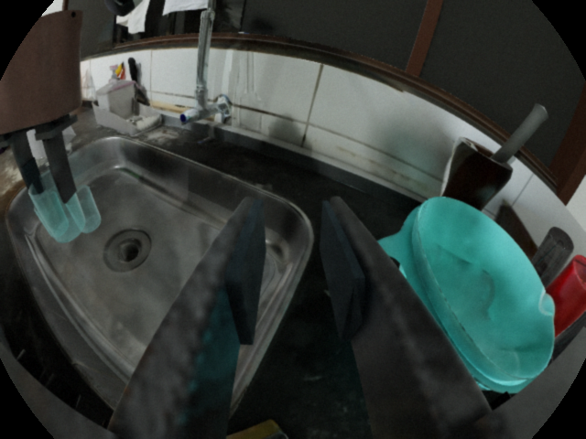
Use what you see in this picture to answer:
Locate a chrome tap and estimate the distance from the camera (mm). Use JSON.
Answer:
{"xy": [203, 65], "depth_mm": 292}

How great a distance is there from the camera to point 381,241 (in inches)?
6.30

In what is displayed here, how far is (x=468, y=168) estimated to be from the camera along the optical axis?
0.23 metres

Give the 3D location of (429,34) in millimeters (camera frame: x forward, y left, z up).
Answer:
(248, -246, 334)

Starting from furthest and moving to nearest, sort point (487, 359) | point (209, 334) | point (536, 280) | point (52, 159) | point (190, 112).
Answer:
point (190, 112)
point (536, 280)
point (52, 159)
point (487, 359)
point (209, 334)

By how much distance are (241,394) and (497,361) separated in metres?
0.26

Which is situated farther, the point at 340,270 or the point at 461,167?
the point at 461,167

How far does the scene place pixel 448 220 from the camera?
23.4 centimetres

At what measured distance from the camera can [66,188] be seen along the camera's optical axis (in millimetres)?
136

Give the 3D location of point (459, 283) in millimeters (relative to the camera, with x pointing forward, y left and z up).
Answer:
(238, -228, -88)

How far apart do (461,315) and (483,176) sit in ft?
0.60

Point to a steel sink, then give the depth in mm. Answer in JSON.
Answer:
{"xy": [301, 245], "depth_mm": 302}

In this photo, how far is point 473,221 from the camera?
228 mm

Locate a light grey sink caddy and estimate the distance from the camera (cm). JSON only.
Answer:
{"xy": [144, 111], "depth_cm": 45.1}

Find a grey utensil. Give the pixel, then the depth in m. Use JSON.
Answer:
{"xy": [513, 144], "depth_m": 0.192}

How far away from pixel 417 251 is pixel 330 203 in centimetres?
11.1

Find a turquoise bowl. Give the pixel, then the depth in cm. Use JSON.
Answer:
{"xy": [501, 333], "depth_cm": 16.0}

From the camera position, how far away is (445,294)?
9.28 inches

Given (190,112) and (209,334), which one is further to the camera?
(190,112)

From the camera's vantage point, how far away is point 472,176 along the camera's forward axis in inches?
8.82

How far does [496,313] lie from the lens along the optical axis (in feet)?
0.61

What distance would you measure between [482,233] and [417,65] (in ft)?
1.02

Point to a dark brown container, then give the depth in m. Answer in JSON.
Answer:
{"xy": [467, 168], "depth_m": 0.227}
